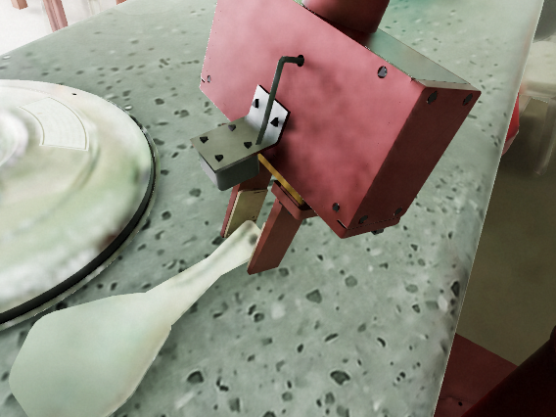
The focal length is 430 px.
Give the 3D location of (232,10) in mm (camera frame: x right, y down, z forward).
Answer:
(-24, -105, 228)

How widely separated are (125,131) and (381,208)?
0.256 metres

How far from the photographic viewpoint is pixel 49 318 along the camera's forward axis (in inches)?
9.00

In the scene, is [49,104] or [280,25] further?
[49,104]

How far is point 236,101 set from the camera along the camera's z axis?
23.7 centimetres

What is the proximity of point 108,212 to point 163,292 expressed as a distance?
8.7 cm

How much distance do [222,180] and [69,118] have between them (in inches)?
8.20

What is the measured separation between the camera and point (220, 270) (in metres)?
0.262

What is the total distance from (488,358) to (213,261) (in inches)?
39.24

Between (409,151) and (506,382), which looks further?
(506,382)

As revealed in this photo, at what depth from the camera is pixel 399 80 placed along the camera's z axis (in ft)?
0.509

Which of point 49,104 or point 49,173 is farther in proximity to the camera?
point 49,104

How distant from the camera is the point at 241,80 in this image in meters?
0.231

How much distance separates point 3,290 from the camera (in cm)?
25.5

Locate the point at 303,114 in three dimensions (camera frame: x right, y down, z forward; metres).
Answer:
(0.012, -0.043, 0.197)

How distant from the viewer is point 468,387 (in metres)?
0.971

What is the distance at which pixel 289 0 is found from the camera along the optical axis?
19.4cm

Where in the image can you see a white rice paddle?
(84,351)
